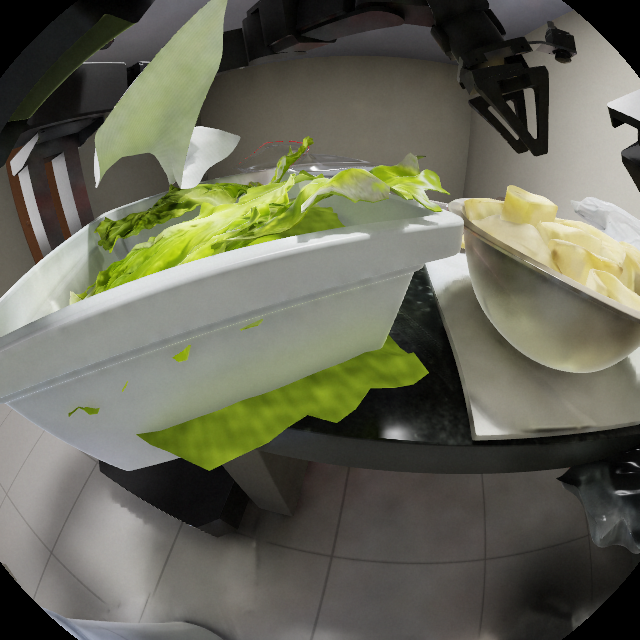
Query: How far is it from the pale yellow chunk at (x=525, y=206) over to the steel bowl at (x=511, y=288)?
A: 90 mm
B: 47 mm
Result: A
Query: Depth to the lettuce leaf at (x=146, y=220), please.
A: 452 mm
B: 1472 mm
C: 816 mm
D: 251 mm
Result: D
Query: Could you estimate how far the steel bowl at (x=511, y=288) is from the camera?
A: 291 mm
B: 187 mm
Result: B
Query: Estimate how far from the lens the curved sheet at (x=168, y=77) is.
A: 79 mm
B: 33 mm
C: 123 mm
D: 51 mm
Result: C
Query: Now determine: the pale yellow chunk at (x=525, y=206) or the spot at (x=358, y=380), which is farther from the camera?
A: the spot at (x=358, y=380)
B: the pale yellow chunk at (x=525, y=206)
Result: B
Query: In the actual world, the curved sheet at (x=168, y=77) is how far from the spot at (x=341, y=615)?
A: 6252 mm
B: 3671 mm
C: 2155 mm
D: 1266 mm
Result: D
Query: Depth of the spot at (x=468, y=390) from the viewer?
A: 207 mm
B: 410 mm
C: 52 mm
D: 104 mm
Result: A
